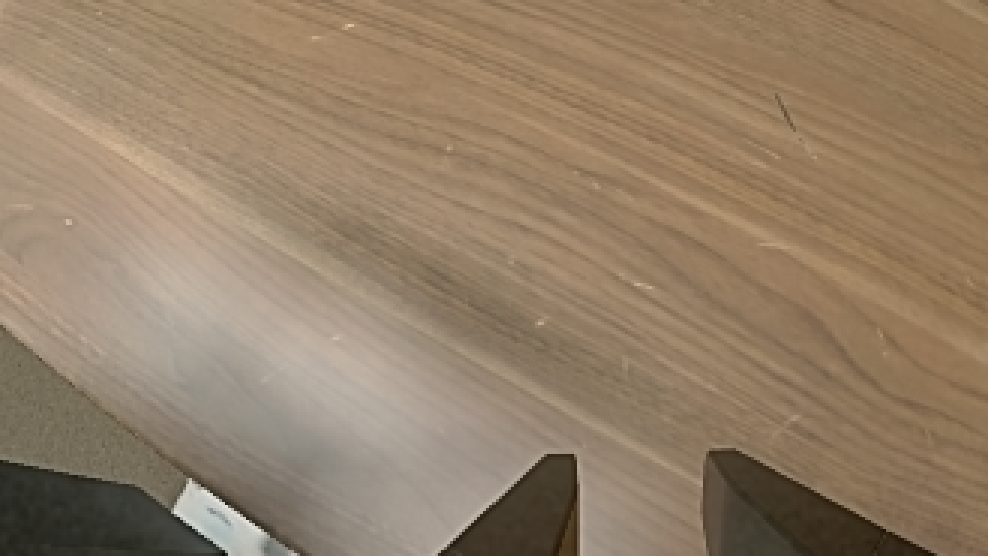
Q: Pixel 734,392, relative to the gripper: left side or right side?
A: right
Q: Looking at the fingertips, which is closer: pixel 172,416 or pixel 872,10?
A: pixel 172,416
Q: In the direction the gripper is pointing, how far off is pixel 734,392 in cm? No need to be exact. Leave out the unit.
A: 21
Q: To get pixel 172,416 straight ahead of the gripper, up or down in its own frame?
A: down
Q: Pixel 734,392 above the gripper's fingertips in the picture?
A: yes
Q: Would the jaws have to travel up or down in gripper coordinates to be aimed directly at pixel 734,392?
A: down
